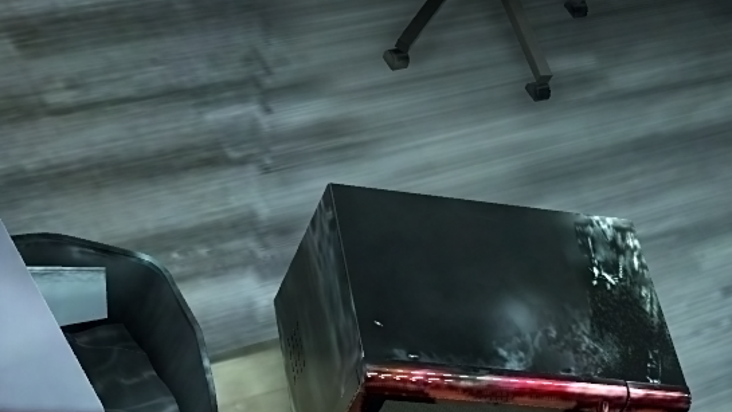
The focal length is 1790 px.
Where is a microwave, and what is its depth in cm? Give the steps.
Location: (545, 306)
Opposite edges: (279, 334), (679, 361)
Apparent size = sqrt((679 - 279)^2 + (361 - 334)^2) = 401 px
Real size: about 56.2 cm
Depth = focal length * real size / apparent size = 1790 * 56.2 / 401 = 250.9 cm
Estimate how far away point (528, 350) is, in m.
2.380
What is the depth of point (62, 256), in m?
2.207
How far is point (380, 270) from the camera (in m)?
2.376
